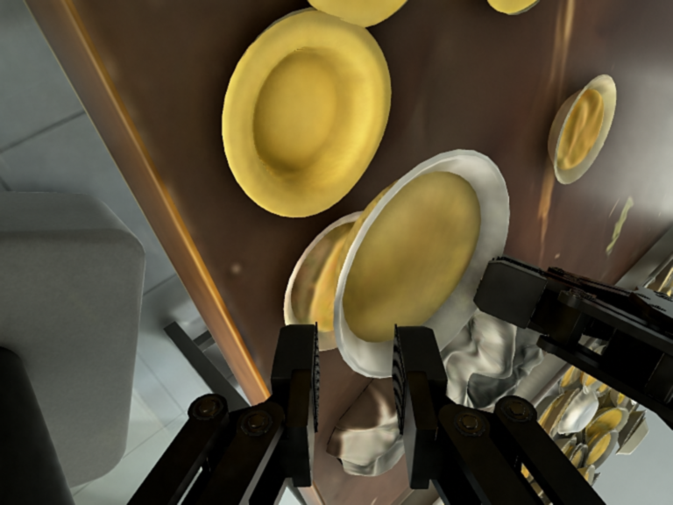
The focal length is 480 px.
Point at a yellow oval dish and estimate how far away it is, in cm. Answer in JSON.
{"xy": [313, 149], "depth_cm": 20.2}
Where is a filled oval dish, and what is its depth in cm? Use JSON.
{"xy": [585, 134], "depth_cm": 33.6}
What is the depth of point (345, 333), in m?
0.137
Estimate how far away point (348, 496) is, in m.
0.359
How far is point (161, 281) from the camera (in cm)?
112.4
